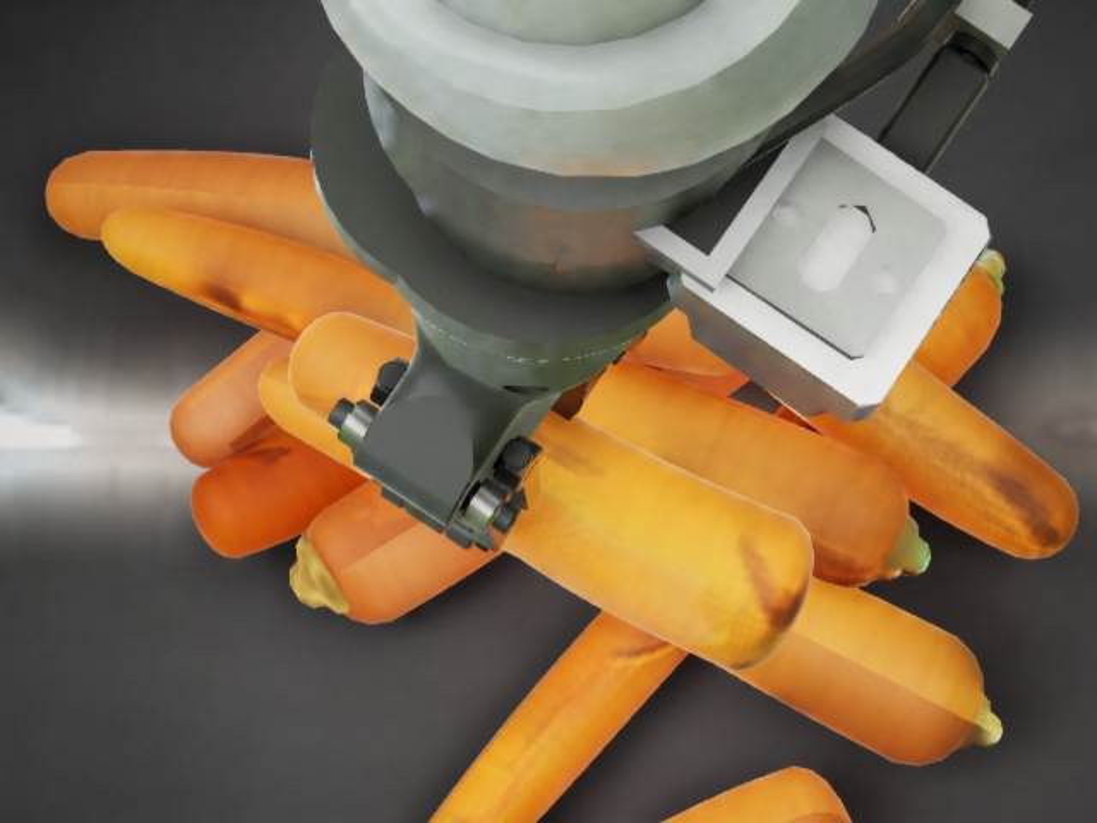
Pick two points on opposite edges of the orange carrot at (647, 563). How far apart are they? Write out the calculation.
True size ≈ 3.8 cm
Edges: (622, 618), (689, 473)
Size in pixels = √((689 - 622)² + (618 - 473)²) = 160 px
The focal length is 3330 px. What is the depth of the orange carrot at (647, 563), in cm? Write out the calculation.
Depth = focal length · true size / size in pixels = 3330 · 3.8 / 160 = 79.1 cm
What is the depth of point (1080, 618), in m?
0.952
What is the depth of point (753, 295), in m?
0.560
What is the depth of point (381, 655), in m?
0.951
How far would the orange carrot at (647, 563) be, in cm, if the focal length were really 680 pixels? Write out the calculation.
Depth = focal length · true size / size in pixels = 680 · 3.8 / 160 = 16.1 cm
